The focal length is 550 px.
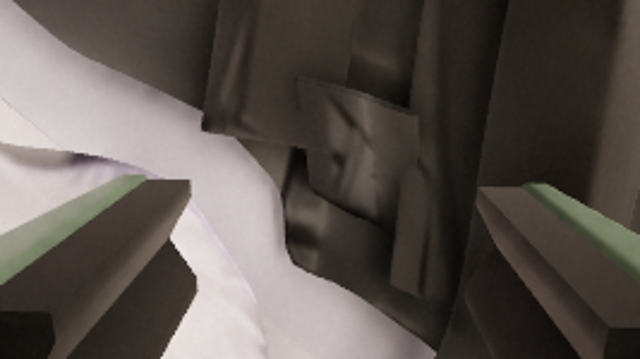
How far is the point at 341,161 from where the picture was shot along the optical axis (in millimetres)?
153

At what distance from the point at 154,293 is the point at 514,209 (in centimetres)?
5.6

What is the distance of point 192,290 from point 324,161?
0.220 feet

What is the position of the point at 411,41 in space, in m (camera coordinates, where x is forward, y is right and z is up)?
(0.143, 0.023, 0.033)

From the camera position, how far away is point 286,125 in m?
0.149

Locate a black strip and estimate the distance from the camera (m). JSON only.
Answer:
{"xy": [341, 120], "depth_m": 0.145}

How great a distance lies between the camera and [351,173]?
6.08 inches

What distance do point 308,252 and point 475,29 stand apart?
0.075 m

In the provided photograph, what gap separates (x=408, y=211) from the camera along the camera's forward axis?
148mm

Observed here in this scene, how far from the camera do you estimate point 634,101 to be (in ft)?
0.386

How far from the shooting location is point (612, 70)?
0.117m

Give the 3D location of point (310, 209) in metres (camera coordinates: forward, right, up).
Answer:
(0.162, -0.002, -0.010)

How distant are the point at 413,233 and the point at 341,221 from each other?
0.076ft

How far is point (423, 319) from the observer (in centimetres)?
15.8

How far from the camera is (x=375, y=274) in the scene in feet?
0.536
